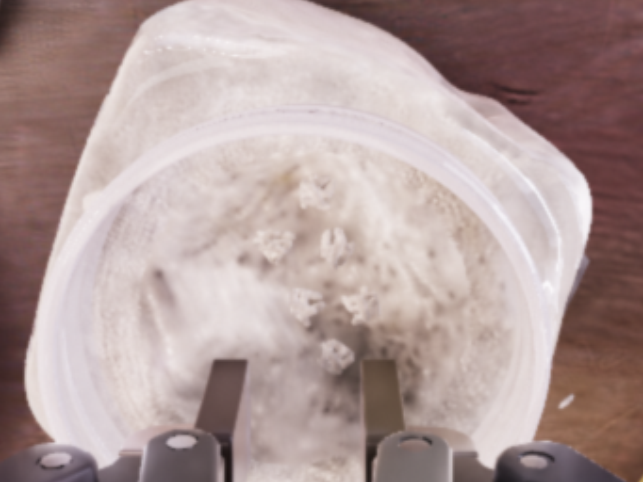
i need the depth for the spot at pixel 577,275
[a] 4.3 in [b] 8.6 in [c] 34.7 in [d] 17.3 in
[b]

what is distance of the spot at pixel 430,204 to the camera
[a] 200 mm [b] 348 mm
[a]

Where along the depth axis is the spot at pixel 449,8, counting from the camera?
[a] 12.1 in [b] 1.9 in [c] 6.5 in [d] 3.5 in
[a]

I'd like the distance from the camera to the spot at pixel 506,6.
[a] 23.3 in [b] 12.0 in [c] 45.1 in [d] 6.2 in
[b]

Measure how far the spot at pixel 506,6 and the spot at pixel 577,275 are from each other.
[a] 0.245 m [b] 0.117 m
[b]

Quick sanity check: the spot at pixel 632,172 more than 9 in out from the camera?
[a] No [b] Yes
[b]

